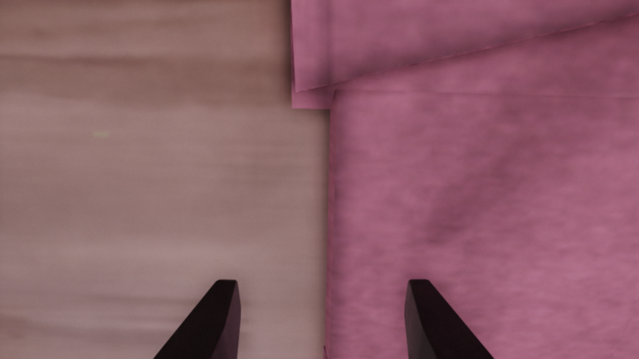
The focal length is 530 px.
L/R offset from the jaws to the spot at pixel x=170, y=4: 25 millimeters left
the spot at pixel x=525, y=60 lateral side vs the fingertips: right
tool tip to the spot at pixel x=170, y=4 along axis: 14 millimeters
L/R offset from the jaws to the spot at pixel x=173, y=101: 27 millimeters left
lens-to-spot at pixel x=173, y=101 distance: 100 millimeters
